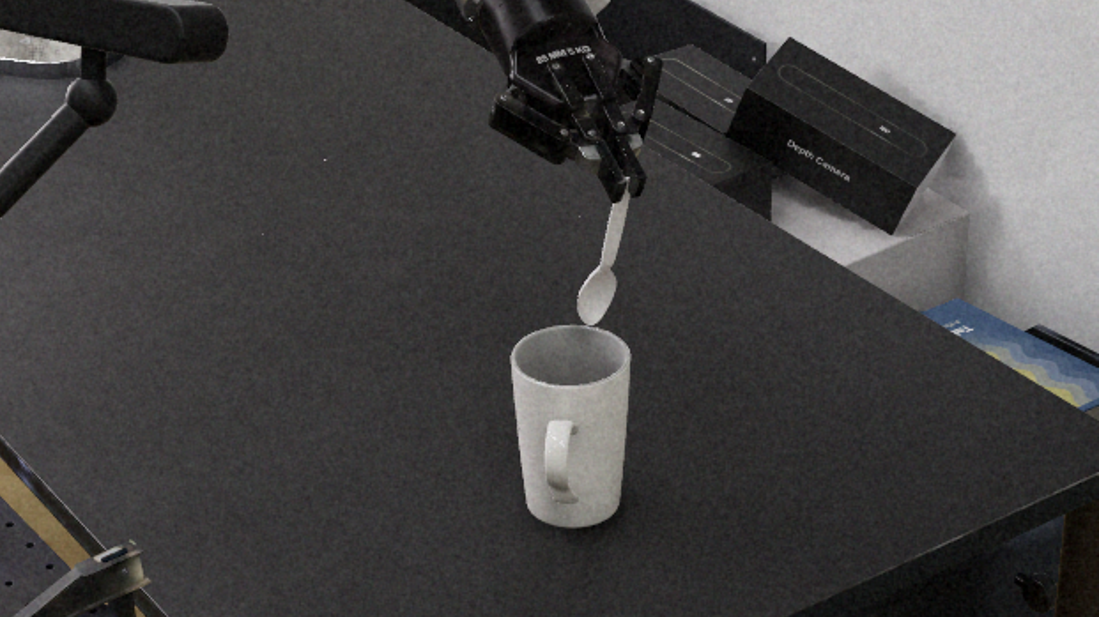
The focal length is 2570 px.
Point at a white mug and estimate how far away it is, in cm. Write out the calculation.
Position in the image: (574, 416)
Opposite edges: (570, 325), (570, 528)
Apparent size = 528 - 325 = 203 px
Actual size ≈ 14.7 cm
Depth = focal length × actual size / apparent size = 2570 × 14.7 / 203 = 186.1 cm
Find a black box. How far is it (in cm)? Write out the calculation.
Position in the image: (837, 108)
Opposite edges: (751, 81), (927, 187)
Apparent size = √((927 - 751)² + (187 - 81)²) = 205 px
Actual size ≈ 20.8 cm
Depth = focal length × actual size / apparent size = 2570 × 20.8 / 205 = 260.8 cm
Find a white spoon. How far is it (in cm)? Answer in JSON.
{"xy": [588, 310], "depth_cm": 183.0}
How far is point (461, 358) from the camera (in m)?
2.072
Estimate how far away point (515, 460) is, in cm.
194.2
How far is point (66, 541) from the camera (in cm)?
316.7
